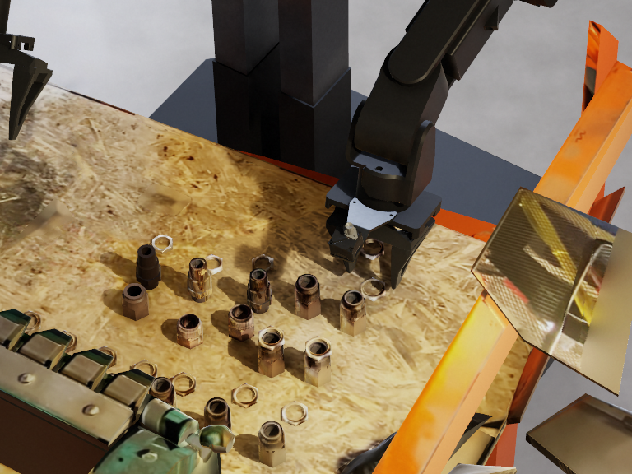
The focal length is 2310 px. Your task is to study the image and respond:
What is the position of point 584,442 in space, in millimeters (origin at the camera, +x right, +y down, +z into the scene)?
(261, 200, 2250)

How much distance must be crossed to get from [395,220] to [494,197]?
0.805m

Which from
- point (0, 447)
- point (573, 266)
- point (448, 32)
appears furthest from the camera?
point (448, 32)

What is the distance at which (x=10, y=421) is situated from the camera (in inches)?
80.87

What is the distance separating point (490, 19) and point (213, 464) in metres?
0.549

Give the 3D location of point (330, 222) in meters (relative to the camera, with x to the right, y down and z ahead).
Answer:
(0.014, -0.014, 2.307)

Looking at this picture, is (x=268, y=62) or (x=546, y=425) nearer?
(x=546, y=425)

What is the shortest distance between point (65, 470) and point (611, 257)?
0.522 metres

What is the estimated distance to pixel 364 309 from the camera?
2.312 meters

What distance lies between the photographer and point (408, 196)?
7.382 ft

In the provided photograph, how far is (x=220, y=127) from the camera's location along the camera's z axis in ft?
9.241

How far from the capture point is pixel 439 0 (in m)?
2.247

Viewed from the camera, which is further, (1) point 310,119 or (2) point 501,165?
(2) point 501,165

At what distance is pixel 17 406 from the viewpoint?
6.654 feet

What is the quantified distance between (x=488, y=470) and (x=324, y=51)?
0.816m

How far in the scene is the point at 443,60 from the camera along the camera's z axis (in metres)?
2.262

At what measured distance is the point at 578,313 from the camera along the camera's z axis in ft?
6.226
